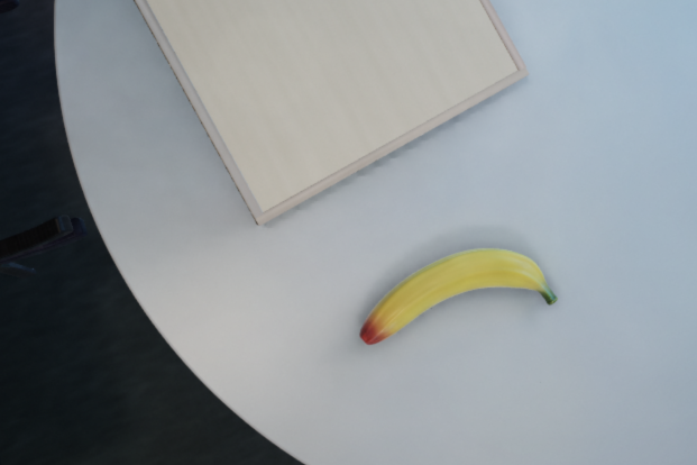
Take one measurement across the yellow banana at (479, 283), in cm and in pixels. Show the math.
True span ~ 15.6 cm
Opposite edges: (375, 307), (540, 270)
Span in the image = sqrt((540 - 375)**2 + (307 - 270)**2) = 169 px
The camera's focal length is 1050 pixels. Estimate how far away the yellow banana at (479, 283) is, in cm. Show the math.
Distance from the camera = focal length * true span / span in the image = 1050 * 15.6 / 169 = 96.9 cm
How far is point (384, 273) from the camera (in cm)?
96.5
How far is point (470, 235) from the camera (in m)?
0.985
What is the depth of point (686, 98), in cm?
104.8
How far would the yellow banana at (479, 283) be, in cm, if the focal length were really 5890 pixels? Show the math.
Distance from the camera = focal length * true span / span in the image = 5890 * 15.6 / 169 = 543.7 cm
